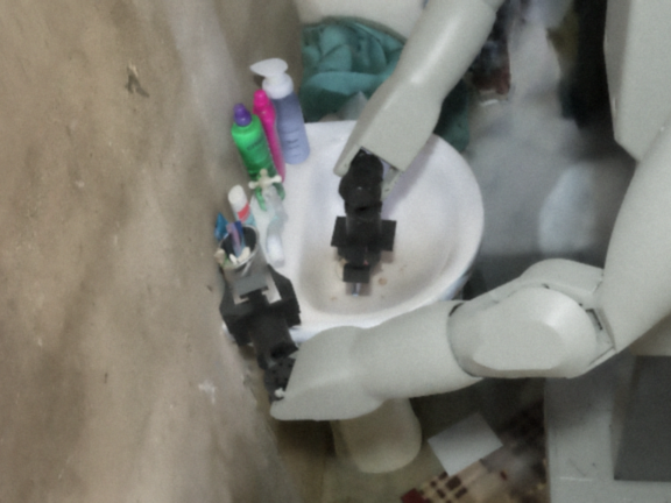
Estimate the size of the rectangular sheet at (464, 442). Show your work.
Real size ~ 14.8 cm
Edges: (438, 458), (490, 428)
Size in the image = sqrt((490 - 438)**2 + (458 - 428)**2) = 60 px
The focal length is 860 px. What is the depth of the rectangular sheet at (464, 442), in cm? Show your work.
Depth = focal length * real size / size in the image = 860 * 14.8 / 60 = 212.1 cm
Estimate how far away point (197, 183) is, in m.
1.275
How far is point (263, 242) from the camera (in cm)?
146.8
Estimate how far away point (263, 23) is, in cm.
161.5
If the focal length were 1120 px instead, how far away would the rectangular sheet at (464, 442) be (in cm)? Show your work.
Depth = focal length * real size / size in the image = 1120 * 14.8 / 60 = 276.3 cm
